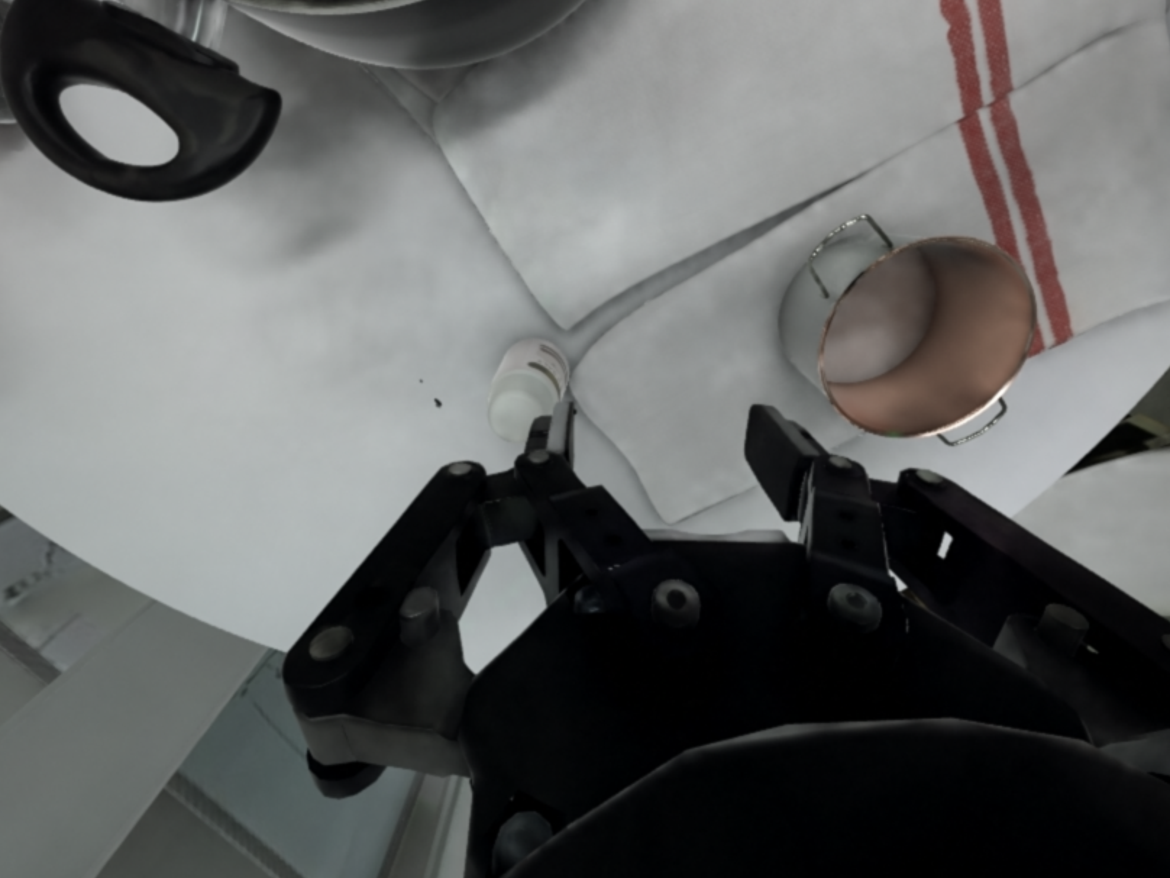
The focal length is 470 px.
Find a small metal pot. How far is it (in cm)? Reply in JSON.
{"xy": [962, 344], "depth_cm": 24.6}
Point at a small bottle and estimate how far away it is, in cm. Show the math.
Position in the image: (537, 362)
Edges: (503, 357), (569, 375)
Size in the image = √((569 - 503)² + (375 - 357)²) = 68 px
Actual size ≈ 4.0 cm
Distance = focal length · actual size / size in the image = 470 · 4.0 / 68 = 27.6 cm
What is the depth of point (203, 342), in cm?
29.5
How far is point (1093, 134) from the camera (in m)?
0.234
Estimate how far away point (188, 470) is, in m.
0.327
